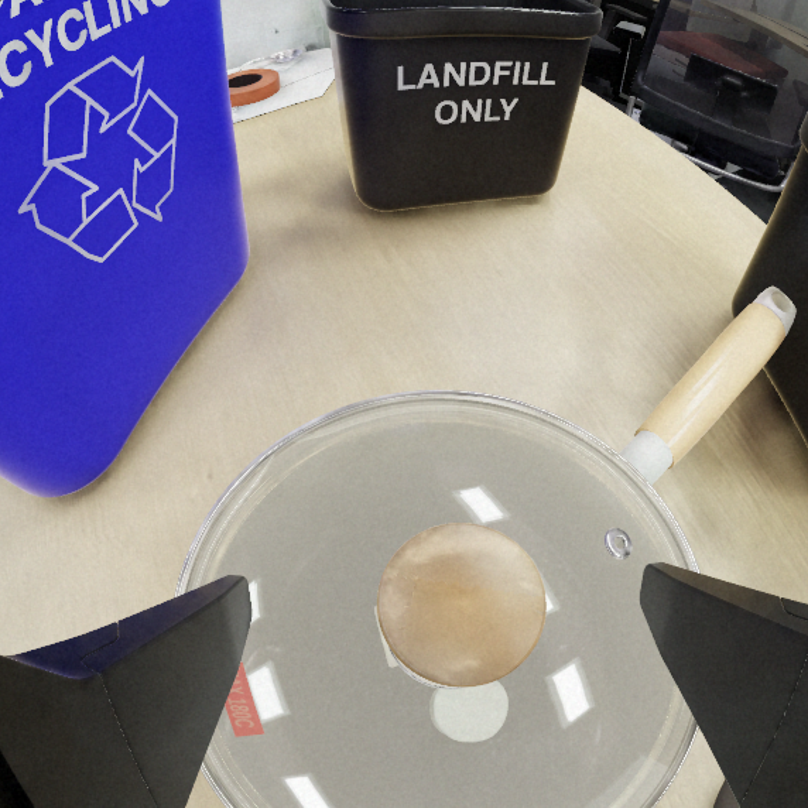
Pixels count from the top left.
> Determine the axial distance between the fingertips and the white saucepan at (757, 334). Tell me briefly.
Approx. 106 mm.
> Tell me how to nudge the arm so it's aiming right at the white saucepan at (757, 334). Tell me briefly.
152 mm right and 58 mm up, then it's aligned.
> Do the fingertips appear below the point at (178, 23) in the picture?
Yes.
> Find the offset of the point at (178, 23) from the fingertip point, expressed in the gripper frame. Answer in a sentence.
That's 116 mm left, 204 mm up and 104 mm forward.
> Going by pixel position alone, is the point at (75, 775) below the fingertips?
Yes.
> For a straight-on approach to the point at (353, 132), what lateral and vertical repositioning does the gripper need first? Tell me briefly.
Roughly 48 mm left and 194 mm up.
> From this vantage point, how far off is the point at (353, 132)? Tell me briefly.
Roughly 322 mm from the viewpoint.
